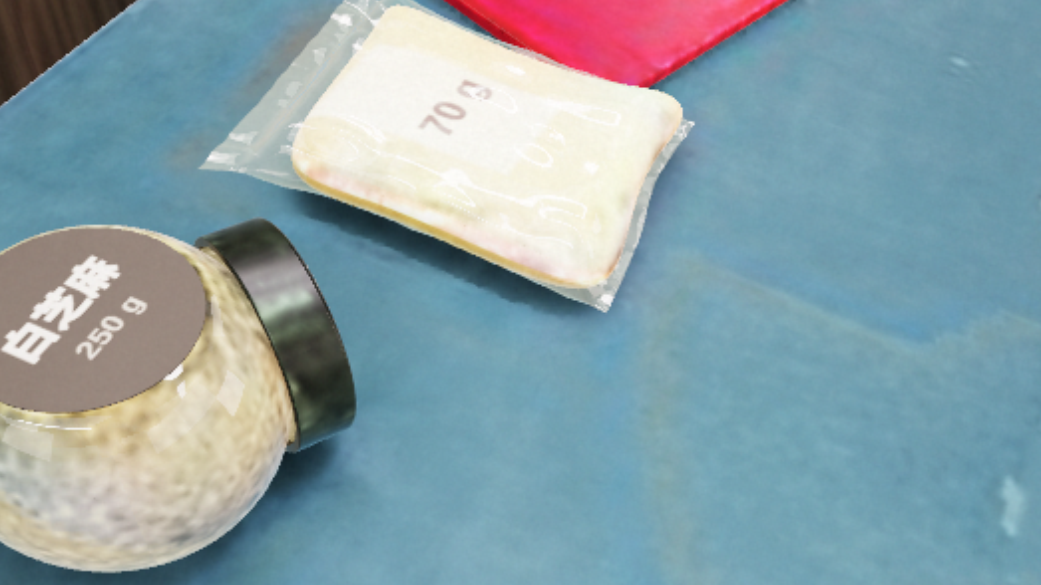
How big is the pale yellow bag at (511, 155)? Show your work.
Physical size ≈ 15.4 cm
Endpoints: (280, 73), (648, 204)
Apparent size = sqrt((648 - 280)^2 + (204 - 73)^2) = 391 px
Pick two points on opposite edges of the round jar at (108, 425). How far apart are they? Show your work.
Physical size ≈ 9.2 cm
Endpoints: (33, 237), (163, 562)
Apparent size = sqrt((163 - 33)^2 + (562 - 237)^2) = 350 px
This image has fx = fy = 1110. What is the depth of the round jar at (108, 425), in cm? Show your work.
Distance = focal length * physical size / apparent size = 1110 * 9.2 / 350 = 29.2 cm
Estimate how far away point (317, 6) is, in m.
0.477
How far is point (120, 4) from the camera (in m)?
0.957
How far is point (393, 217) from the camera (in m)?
0.400
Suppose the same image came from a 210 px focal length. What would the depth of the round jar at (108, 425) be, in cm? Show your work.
Distance = focal length * physical size / apparent size = 210 * 9.2 / 350 = 5.5 cm
